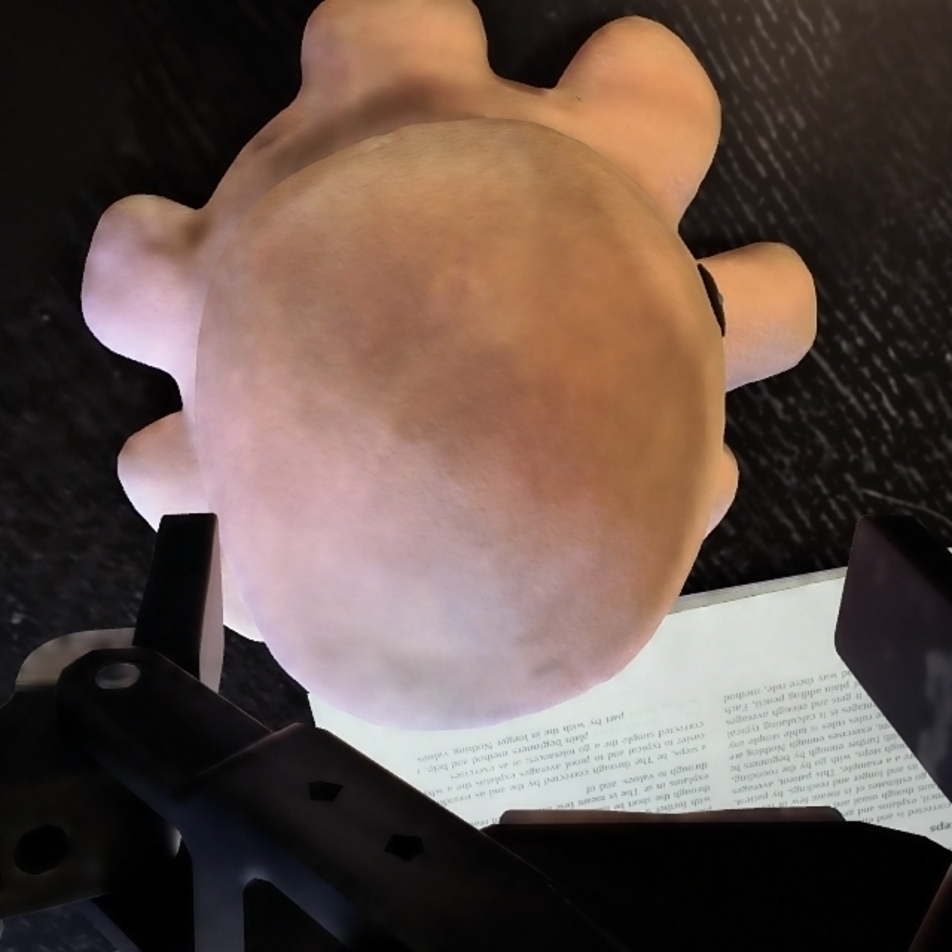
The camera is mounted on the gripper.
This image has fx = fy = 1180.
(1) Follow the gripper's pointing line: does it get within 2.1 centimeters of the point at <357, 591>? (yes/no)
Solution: no
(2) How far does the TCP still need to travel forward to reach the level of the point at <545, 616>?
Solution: 1.8 centimeters from the fingertips.
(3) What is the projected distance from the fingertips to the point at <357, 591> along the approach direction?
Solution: Something like 2.6 centimeters.
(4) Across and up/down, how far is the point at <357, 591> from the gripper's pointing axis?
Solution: Move the gripper 2.2 centimeters to the left and 2.3 centimeters down.
